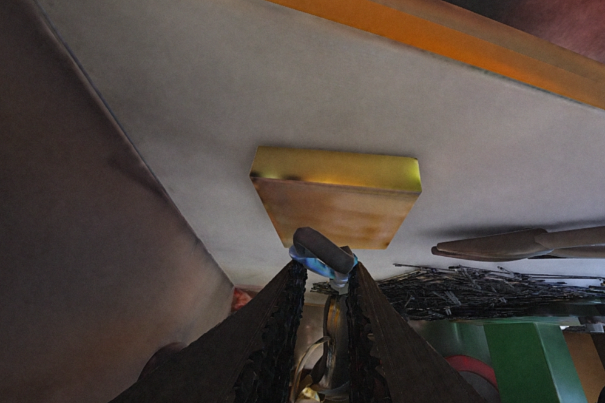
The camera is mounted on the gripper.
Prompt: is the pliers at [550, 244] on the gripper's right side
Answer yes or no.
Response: yes

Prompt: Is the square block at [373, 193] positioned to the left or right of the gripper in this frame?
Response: Right.

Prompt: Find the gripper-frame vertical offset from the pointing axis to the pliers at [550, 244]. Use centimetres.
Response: Move 2.2 cm down.

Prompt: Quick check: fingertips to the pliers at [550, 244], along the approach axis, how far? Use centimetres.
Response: 4.6 cm forward.

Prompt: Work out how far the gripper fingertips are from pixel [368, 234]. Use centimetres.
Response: About 4.1 cm from pixel [368, 234].

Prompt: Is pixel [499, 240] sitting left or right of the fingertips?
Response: Right.

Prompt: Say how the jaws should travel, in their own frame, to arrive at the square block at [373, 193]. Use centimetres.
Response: Move 1.9 cm right, 2.7 cm up and 1.5 cm forward.

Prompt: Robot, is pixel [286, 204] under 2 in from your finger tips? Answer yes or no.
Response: yes

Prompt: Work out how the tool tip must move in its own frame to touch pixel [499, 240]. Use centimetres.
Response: The fingertips will meet pixel [499, 240] after a gripper-frame move of 10.3 cm right, 2.2 cm down and 5.0 cm forward.

